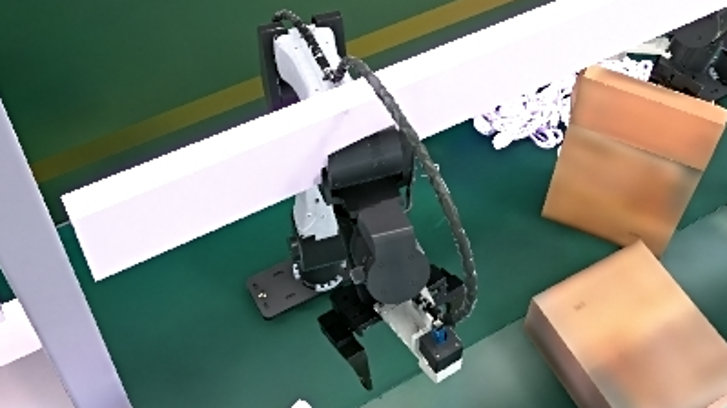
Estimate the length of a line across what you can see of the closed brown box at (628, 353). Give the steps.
Physical size ≈ 20.7 cm
Endpoints: (569, 395), (695, 306)
Apparent size = √((695 − 569)² + (395 − 306)²) = 154 px
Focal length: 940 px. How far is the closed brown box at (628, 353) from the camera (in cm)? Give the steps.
Distance from the camera = focal length × physical size / apparent size = 940 × 20.7 / 154 = 126.4 cm
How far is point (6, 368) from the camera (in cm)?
81.3
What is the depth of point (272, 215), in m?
1.407
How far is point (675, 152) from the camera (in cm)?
123.4
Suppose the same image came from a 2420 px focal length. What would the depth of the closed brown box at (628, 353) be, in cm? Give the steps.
Distance from the camera = focal length × physical size / apparent size = 2420 × 20.7 / 154 = 325.3 cm
